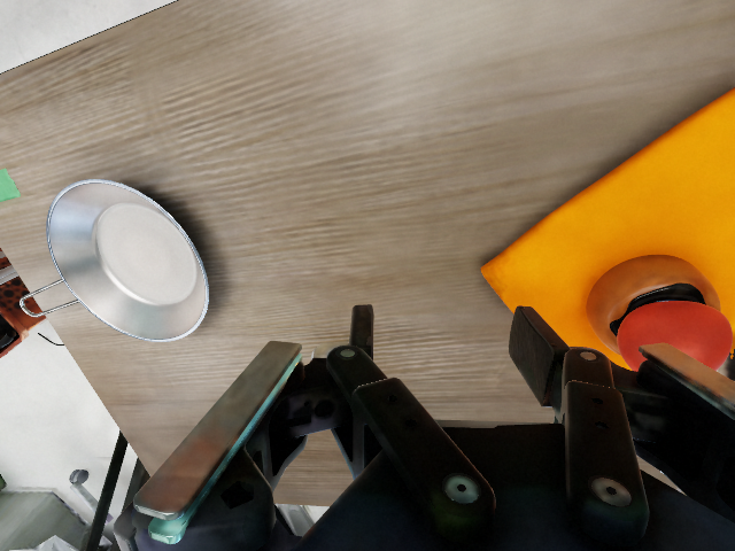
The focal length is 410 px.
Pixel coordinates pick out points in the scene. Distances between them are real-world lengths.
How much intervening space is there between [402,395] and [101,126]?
1.004 ft

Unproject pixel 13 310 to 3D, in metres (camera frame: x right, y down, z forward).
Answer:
(-1.061, 0.105, 1.232)

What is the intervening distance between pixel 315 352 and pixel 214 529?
67 millimetres

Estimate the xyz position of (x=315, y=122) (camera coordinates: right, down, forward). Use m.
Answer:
(-0.032, -0.095, 0.254)

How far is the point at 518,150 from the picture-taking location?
235 mm

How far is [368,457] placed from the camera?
0.100 m

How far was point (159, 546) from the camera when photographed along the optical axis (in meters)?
0.067

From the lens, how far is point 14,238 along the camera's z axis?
359mm

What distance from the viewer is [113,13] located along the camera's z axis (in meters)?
0.953

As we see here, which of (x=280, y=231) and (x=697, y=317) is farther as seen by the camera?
(x=280, y=231)

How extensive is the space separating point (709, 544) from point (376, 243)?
0.229m

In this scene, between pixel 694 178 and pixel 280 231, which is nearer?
pixel 694 178

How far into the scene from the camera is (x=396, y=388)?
9.8 centimetres

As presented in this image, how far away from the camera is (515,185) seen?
24.4 cm

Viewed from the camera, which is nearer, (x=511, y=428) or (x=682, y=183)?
(x=511, y=428)

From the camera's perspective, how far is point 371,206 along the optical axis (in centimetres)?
27.0

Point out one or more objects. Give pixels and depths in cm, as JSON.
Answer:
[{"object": "orange black toy", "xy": [647, 279], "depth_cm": 21.1}, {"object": "metal pan", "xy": [131, 246], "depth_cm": 33.1}]

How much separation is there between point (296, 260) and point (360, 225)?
0.057 meters
